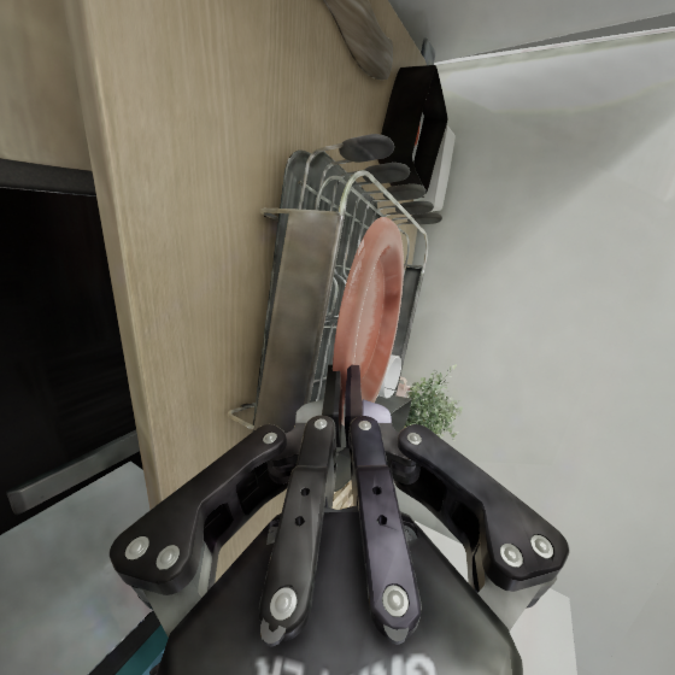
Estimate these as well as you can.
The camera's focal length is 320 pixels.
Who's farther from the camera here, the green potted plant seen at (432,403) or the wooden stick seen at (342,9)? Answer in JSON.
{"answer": "green potted plant"}

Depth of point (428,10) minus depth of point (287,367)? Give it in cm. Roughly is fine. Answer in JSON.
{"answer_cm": 20}

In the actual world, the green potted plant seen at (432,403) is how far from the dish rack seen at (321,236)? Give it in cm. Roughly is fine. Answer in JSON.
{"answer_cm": 60}

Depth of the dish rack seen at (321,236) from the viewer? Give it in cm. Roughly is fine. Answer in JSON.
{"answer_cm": 31}

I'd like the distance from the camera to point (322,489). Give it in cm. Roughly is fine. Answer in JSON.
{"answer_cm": 10}

